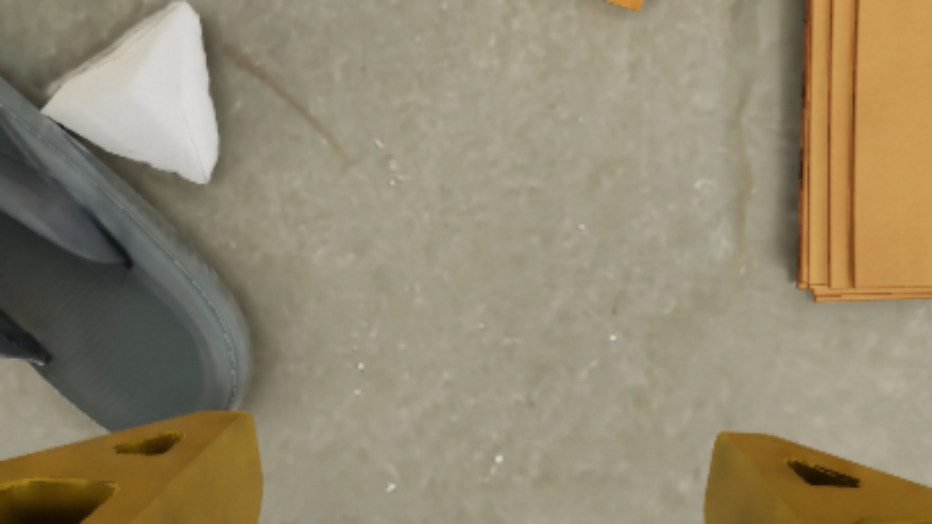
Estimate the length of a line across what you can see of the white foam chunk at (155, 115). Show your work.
Actual size ≈ 6.0 cm
Edge pixels: (111, 51), (201, 183)
Size in pixels = √((201 − 111)² + (183 − 51)²) = 160 px
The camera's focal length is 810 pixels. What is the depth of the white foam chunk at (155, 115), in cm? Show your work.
Depth = focal length × actual size ÷ size in pixels = 810 × 6.0 ÷ 160 = 30.4 cm
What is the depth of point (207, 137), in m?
0.325
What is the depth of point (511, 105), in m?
0.327
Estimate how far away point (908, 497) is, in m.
0.072
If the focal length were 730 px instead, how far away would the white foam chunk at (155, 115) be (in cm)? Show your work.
Depth = focal length × actual size ÷ size in pixels = 730 × 6.0 ÷ 160 = 27.4 cm
